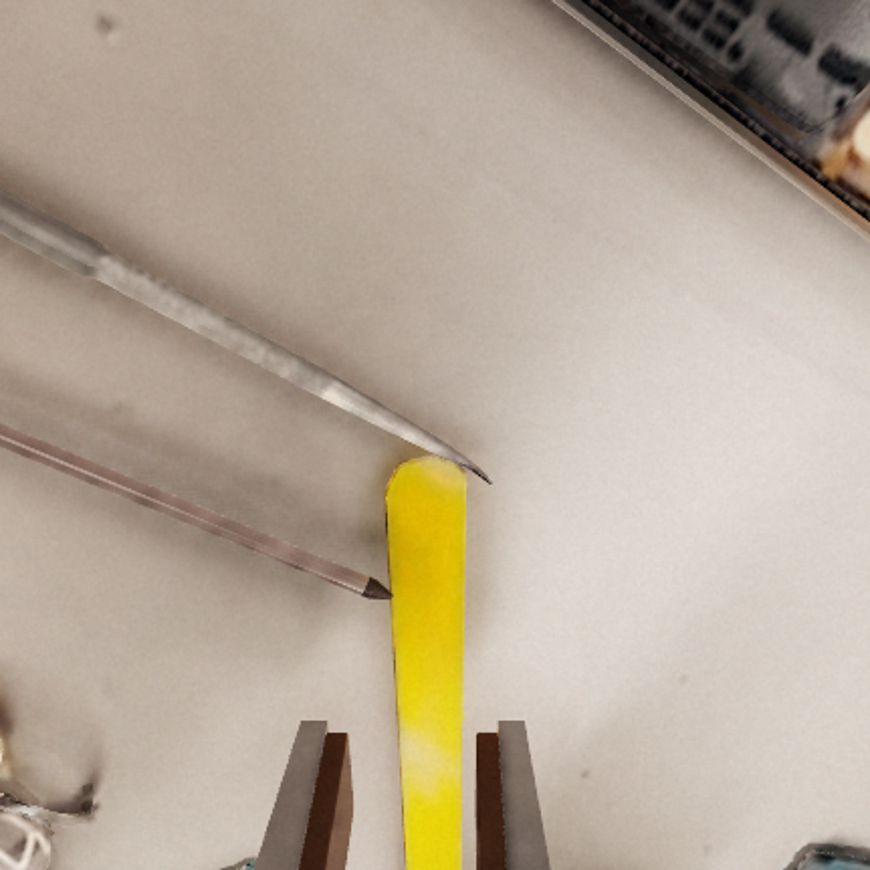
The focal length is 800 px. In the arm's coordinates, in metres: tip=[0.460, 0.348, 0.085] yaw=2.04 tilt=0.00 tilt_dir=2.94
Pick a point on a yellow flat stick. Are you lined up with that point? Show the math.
Yellow flat stick: at (437, 798)
Going straight down, the gripper lands at: (419, 678)
Error right in the image ~ 0.003 m
Error up in the image ~ -0.026 m
Image right, in the arm's axes = (cos(yaw), sin(yaw)) = (cos(2.04), sin(2.04)) = (-0.452, 0.892)
Image up, in the arm's axes = (-sin(yaw), cos(yaw)) = (-0.892, -0.452)
Move = error right * image right + error up * image up = 0.003 * (-0.452, 0.892) + (-0.026) * (-0.892, -0.452) = (0.022, 0.014) m
Goal = tip + move = (0.460, 0.348) + (0.022, 0.014) = (0.482, 0.362) m
Distance to move = sqrt(0.022**2 + 0.014**2) = 0.026 m
Lined up (within 0.02 m)? 0.026 >= 0.02, so no
